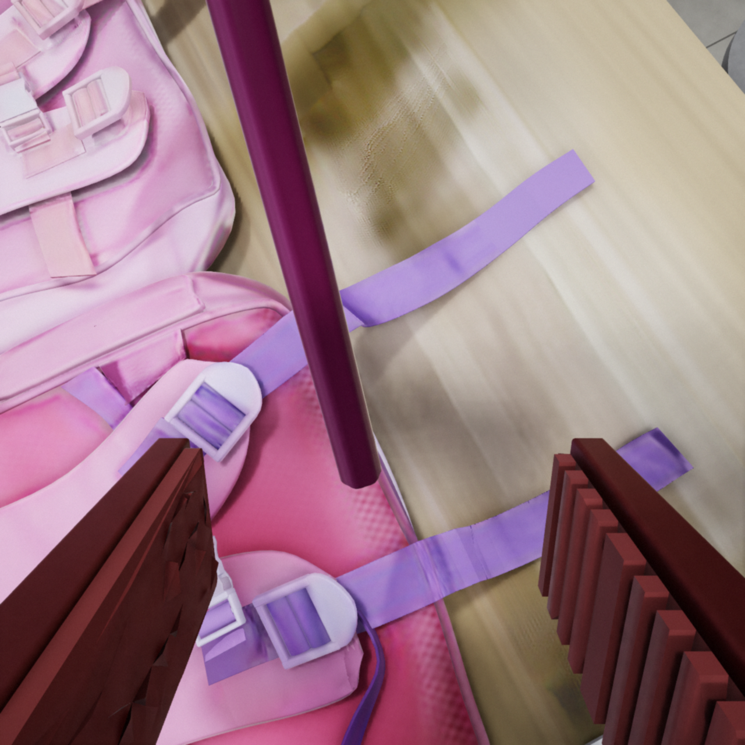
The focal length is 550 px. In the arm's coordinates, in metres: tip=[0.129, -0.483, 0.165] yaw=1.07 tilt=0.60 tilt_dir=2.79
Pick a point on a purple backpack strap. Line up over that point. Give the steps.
Purple backpack strap: pixel (382, 602)
Spot straight below the gripper: (418, 516)
Offset right in the picture ≈ -0.015 m
Offset up in the picture ≈ -0.035 m
Picture right, in the arm's axes = (cos(yaw), sin(yaw)) = (cos(1.07), sin(1.07)) = (0.480, 0.877)
Picture up, in the arm's axes = (-sin(yaw), cos(yaw)) = (-0.877, 0.480)
Move = offset right × picture right + offset up × picture up = -0.015 × (0.480, 0.877) + (-0.035) × (-0.877, 0.480) = (0.023, -0.030) m
Target = tip + move = (0.129, -0.483) + (0.023, -0.030) = (0.152, -0.513) m
Distance to move = √(0.023² + (-0.030)²) = 0.038 m
Lined up before the move (within 0.02 m)? 0.038 ≥ 0.02, so no
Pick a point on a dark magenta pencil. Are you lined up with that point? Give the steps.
Dark magenta pencil: pixel (301, 218)
Spot straight below the gripper: (418, 516)
Offset right in the picture ≈ -0.011 m
Offset up in the picture ≈ 0.044 m
Picture right, in the arm's axes = (cos(yaw), sin(yaw)) = (cos(1.07), sin(1.07)) = (0.480, 0.877)
Picture up, in the arm's axes = (-sin(yaw), cos(yaw)) = (-0.877, 0.480)
Move = offset right × picture right + offset up × picture up = -0.011 × (0.480, 0.877) + 0.044 × (-0.877, 0.480) = (-0.044, 0.011) m
Target = tip + move = (0.129, -0.483) + (-0.044, 0.011) = (0.085, -0.472) m
Distance to move = √((-0.044)² + 0.011²) = 0.045 m
Lined up (within 0.02 m)? 0.045 ≥ 0.02, so no
